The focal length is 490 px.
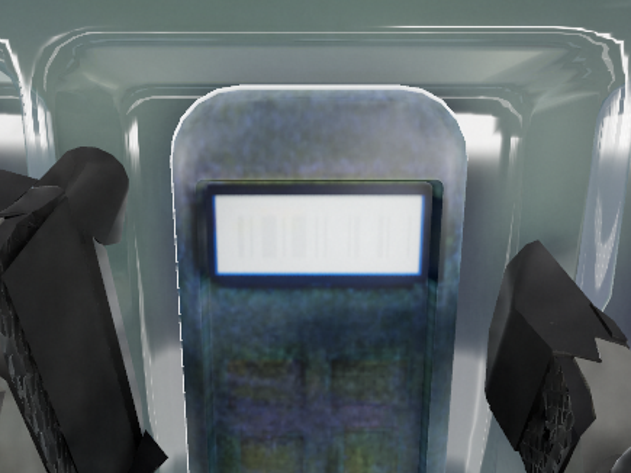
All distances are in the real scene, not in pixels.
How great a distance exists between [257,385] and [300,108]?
0.05 meters

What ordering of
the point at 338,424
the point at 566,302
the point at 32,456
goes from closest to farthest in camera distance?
1. the point at 32,456
2. the point at 566,302
3. the point at 338,424

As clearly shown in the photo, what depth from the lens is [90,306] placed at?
0.224 ft

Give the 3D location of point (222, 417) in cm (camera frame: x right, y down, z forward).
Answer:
(-1.9, 3.6, 9.7)

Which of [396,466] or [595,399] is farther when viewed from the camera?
[396,466]

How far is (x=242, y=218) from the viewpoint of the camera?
8.9 centimetres

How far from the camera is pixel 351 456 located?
0.325ft

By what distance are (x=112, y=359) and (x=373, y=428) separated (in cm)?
5.2

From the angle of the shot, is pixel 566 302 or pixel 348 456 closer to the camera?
pixel 566 302

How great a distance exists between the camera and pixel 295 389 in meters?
0.10

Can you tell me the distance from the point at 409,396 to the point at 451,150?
48mm

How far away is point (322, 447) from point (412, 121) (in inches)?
2.59

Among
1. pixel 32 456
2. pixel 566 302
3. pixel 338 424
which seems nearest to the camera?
pixel 32 456

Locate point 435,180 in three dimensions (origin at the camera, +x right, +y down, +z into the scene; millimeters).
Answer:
(21, -10, 85)

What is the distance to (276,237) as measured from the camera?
9.0 cm

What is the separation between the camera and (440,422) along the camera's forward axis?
0.310ft

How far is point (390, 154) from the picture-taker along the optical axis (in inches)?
3.28

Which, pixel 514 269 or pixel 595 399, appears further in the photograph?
pixel 514 269

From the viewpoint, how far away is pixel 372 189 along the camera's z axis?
0.09 metres

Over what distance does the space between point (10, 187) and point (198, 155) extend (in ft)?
0.10

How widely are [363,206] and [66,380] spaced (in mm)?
55

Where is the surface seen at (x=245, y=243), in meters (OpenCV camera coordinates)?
(-0.013, 0.001, 0.090)

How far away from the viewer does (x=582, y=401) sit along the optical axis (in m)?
0.06
